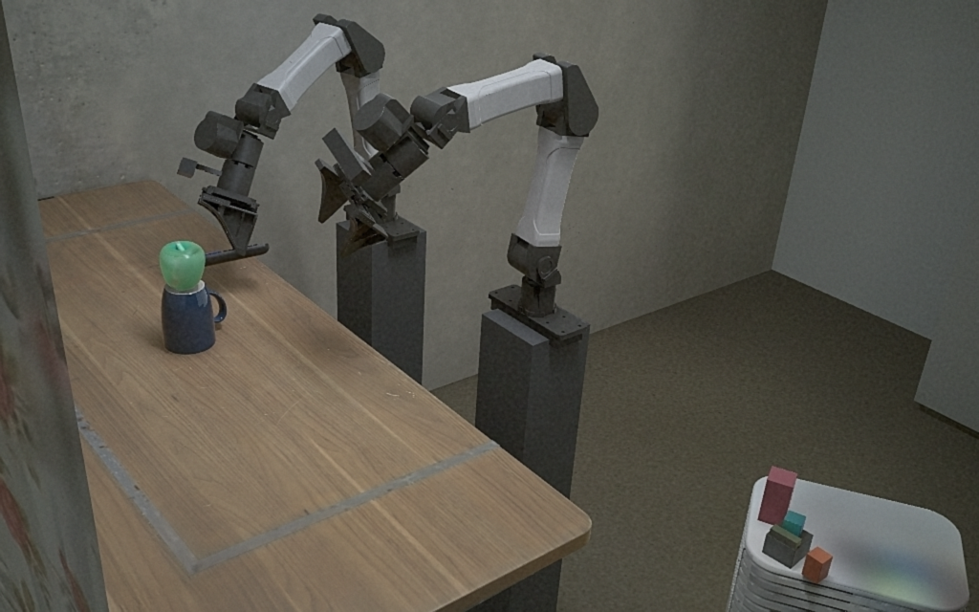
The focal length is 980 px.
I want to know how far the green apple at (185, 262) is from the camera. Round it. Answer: 5 ft
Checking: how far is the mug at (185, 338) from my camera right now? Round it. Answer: 5 ft
